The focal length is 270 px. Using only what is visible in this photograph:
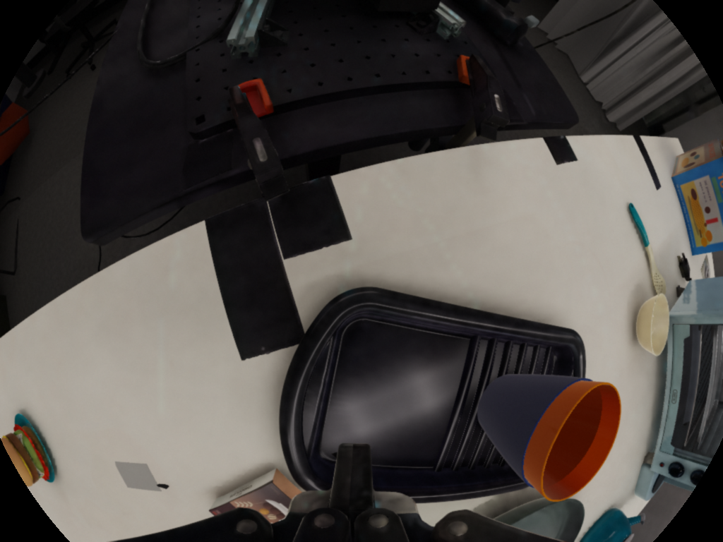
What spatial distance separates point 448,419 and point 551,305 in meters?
0.14

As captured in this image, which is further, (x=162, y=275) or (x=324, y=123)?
(x=324, y=123)

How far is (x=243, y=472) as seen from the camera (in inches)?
6.38

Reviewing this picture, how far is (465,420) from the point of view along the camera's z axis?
186mm

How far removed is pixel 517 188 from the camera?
0.713 feet

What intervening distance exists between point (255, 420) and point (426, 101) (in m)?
0.30

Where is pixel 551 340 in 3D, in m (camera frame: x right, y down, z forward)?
(0.150, 0.055, 0.176)

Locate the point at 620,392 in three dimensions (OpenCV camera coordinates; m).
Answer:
(0.340, 0.160, 0.219)

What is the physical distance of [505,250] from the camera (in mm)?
208

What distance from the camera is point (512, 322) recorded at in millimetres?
171

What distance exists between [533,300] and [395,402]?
0.480 feet

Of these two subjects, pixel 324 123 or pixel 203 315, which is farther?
pixel 324 123

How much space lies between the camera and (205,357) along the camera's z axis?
170 mm

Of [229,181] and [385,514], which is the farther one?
[229,181]

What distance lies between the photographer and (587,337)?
8.47 inches

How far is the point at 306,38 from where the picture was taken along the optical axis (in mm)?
189

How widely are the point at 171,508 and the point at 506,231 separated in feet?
1.33

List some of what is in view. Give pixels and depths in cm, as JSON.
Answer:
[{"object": "slotted spoon", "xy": [655, 275], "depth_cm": 24.6}, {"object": "small cream bowl", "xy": [657, 320], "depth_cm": 22.0}, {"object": "orange cup", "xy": [560, 467], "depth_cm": 12.0}, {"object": "blue cup", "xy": [520, 408], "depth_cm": 13.2}]
